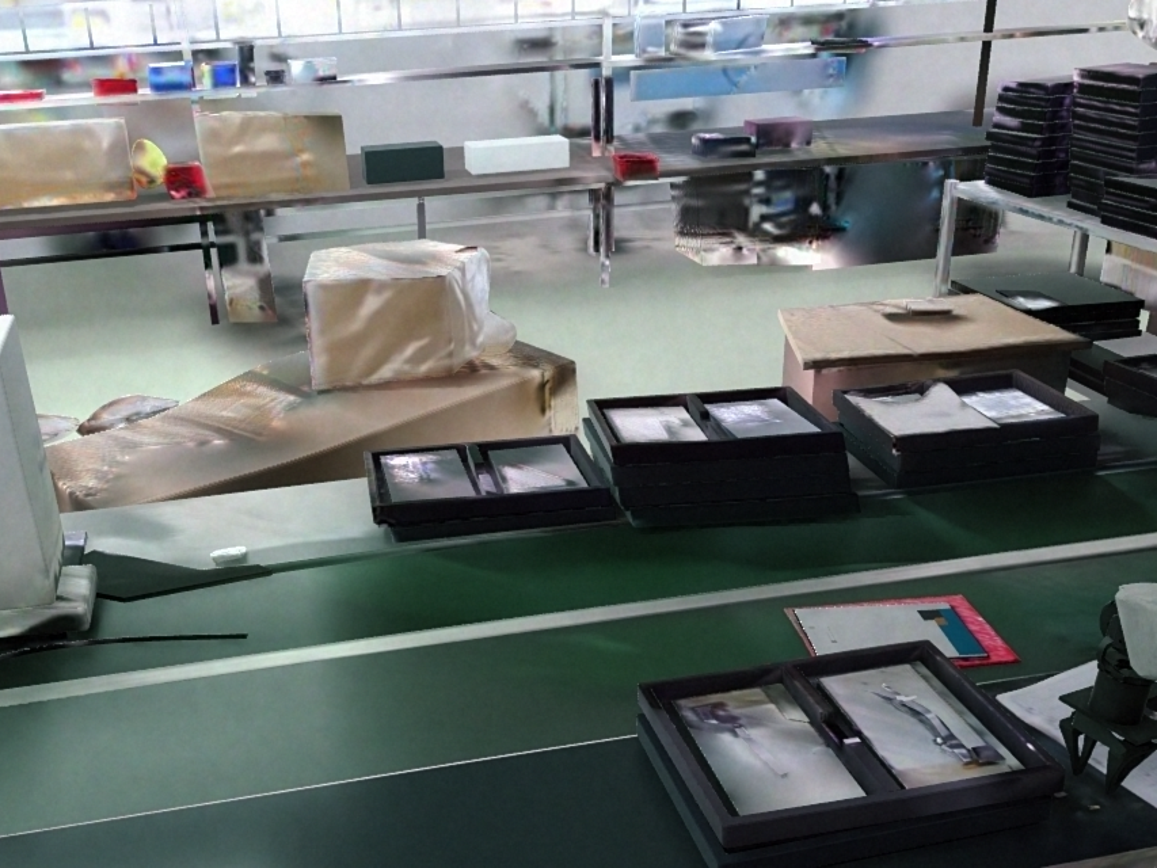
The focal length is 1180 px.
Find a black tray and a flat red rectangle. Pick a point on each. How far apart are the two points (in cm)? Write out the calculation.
Black tray: pixel (758, 826), depth ≈ 133.5 cm
Flat red rectangle: pixel (994, 640), depth ≈ 179.0 cm
Gap in the image plane ≈ 49.0 cm
Depth gap = 179.0 − 133.5 = 45.5 cm
Total distance = √(gap in the image plane² + depth gap²) = √(49.0² + 45.5²) = 66.9 cm
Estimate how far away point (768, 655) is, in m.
1.787
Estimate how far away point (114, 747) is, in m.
1.647
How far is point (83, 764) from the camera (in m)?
1.617
